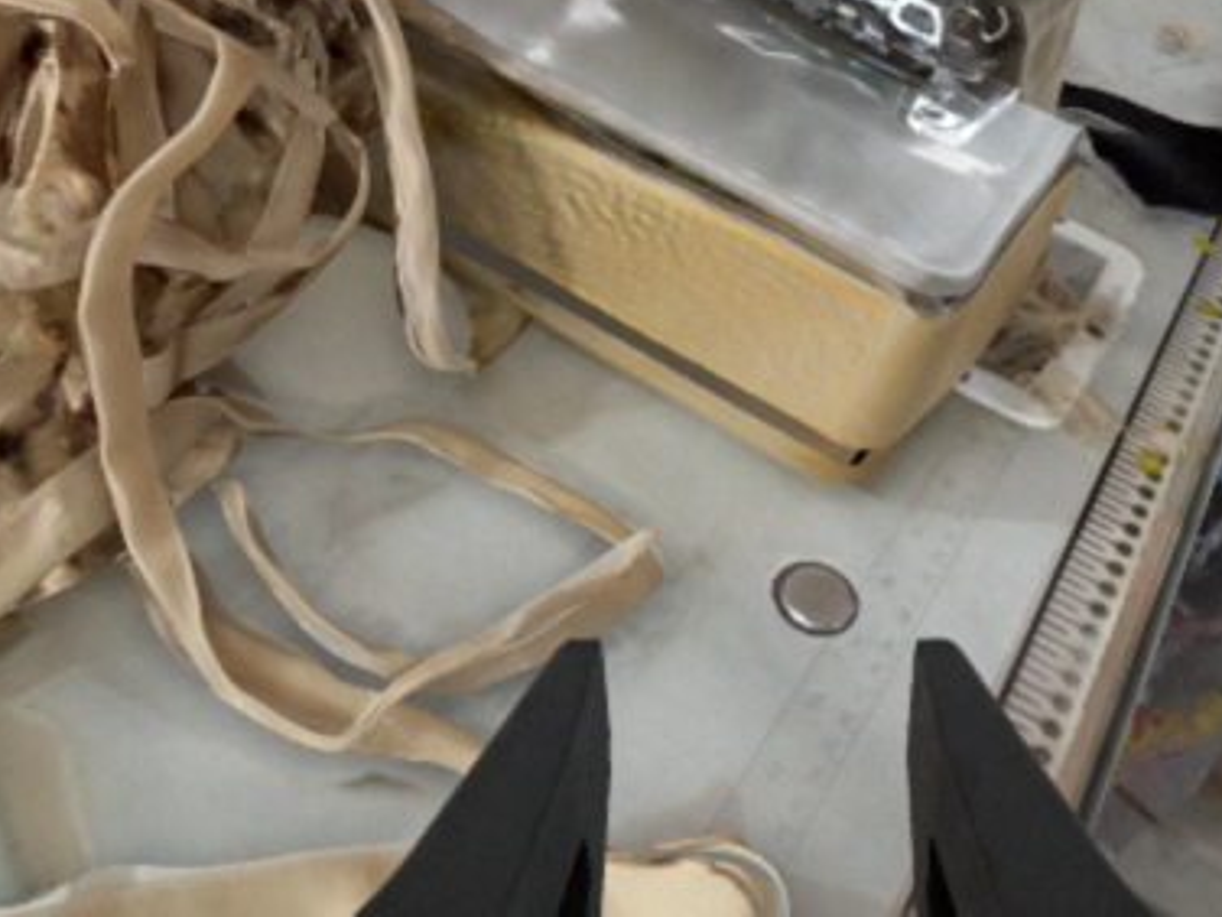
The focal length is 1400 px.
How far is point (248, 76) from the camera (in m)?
0.31
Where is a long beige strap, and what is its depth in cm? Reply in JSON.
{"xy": [121, 456], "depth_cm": 32.4}
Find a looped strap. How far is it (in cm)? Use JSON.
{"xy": [414, 434], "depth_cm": 39.3}
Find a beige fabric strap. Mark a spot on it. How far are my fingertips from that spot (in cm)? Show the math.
Where the fingertips would meet: at (759, 689), depth ≈ 11.6 cm
Beige fabric strap: at (268, 681), depth ≈ 32.8 cm
Ahead = object depth - fingertip depth = 32.8 - 11.6 = 21.2 cm
Right of the fingertips ≈ -11.6 cm
Down from the fingertips ≈ 5.2 cm
Distance = √(ahead² + right² + down²) = √(21.2² + (-11.6)² + 5.2²) = 24.7 cm
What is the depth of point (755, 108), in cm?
40.3
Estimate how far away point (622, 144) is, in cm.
39.4
